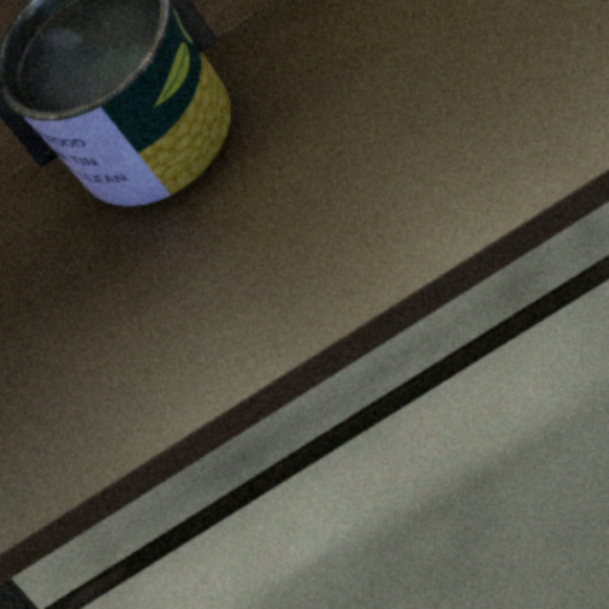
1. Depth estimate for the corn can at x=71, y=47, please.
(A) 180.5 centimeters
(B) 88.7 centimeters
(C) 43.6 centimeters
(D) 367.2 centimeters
(C) 43.6 centimeters
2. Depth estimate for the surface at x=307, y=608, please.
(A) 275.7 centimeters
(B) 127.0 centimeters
(B) 127.0 centimeters
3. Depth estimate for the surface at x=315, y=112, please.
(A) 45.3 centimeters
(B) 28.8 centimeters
(A) 45.3 centimeters
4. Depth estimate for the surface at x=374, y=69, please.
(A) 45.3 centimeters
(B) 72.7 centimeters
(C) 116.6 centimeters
(A) 45.3 centimeters
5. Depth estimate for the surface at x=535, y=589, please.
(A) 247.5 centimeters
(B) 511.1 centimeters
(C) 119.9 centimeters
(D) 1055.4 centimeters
(C) 119.9 centimeters
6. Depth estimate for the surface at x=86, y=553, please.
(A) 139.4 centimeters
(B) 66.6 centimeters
(A) 139.4 centimeters
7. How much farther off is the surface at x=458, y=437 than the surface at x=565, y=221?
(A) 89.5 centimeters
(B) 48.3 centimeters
(A) 89.5 centimeters
